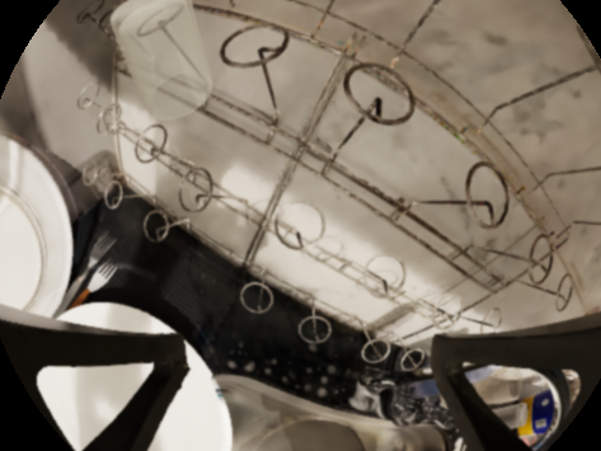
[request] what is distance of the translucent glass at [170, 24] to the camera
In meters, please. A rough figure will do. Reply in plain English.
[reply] The distance between the lens and the translucent glass at [170, 24] is 0.08 metres.
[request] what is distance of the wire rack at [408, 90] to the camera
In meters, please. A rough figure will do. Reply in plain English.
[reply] The distance between the lens and the wire rack at [408, 90] is 0.09 metres.
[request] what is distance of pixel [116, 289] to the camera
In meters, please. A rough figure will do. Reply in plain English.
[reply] The distance between the lens and pixel [116, 289] is 0.26 metres.
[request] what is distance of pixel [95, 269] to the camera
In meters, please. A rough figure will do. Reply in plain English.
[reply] The distance between the lens and pixel [95, 269] is 0.26 metres.
